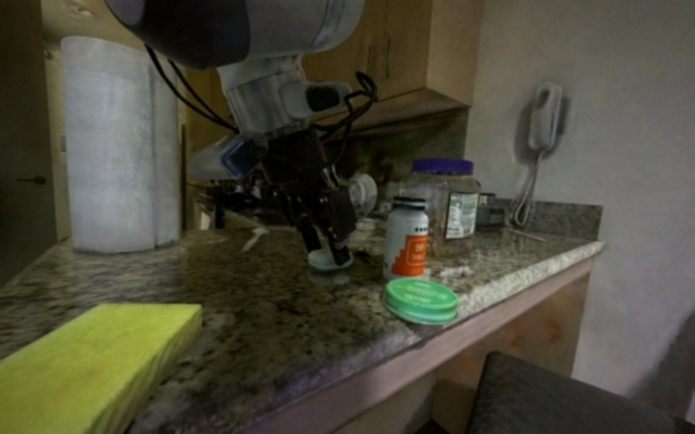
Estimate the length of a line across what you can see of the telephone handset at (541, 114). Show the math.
True span ≈ 21.3 cm
Opposite edges: (536, 149), (546, 81)
Span in pixels = √((546 - 536)² + (149 - 81)²) = 69 px
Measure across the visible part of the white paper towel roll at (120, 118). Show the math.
True span ≈ 27.9 cm
Opposite edges: (117, 43), (128, 251)
Span in pixels = √((128 - 117)² + (251 - 43)²) = 208 px
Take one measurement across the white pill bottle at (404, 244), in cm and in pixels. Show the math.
True span ≈ 4.8 cm
Opposite edges: (385, 243), (425, 247)
Span in pixels = √((425 - 385)² + (247 - 243)²) = 40 px
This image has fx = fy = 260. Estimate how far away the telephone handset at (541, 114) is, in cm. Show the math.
Depth = focal length × true span / span in pixels = 260 × 21.3 / 69 = 80.3 cm
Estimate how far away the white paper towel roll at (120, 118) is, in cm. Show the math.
Depth = focal length × true span / span in pixels = 260 × 27.9 / 208 = 34.9 cm
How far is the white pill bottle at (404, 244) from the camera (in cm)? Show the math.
Depth = focal length × true span / span in pixels = 260 × 4.8 / 40 = 31.2 cm
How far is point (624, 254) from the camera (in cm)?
75.2
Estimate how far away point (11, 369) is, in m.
0.121
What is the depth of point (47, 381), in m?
0.116
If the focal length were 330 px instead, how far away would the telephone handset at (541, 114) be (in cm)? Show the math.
Depth = focal length × true span / span in pixels = 330 × 21.3 / 69 = 101.9 cm
